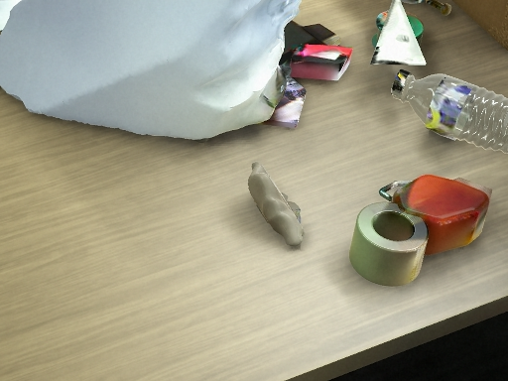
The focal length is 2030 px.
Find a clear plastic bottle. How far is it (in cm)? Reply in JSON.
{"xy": [462, 113], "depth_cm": 234.7}
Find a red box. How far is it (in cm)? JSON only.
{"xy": [307, 63], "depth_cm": 242.6}
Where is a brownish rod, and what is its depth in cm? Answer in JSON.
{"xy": [445, 8], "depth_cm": 256.1}
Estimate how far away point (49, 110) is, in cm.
231.5
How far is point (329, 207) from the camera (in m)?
2.275
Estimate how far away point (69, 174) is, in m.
2.261
